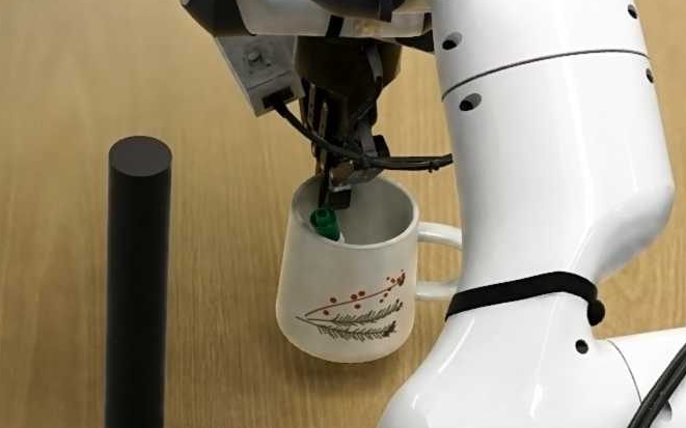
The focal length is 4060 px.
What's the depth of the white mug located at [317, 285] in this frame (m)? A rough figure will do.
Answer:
2.8 metres
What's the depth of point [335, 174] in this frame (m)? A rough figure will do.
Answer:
2.8 metres
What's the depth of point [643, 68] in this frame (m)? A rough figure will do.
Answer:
2.1 metres
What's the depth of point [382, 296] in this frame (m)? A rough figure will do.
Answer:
2.8 metres
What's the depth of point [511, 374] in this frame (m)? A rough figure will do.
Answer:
2.0 metres
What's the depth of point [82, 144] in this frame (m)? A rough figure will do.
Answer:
3.1 metres
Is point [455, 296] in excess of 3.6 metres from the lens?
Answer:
no
